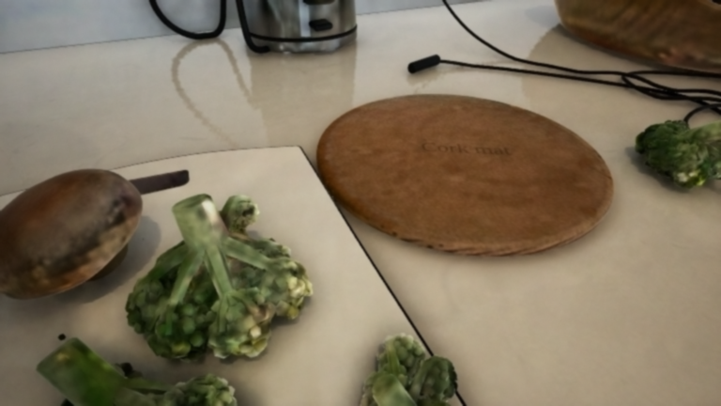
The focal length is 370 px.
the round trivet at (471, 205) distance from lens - 19.9 cm
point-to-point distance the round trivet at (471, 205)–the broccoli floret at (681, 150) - 13.5 cm
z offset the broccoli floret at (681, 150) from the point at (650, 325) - 6.9 cm
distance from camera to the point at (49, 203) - 13.0 cm
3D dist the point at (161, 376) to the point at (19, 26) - 48.9 cm
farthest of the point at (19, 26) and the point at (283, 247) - The point at (19, 26)
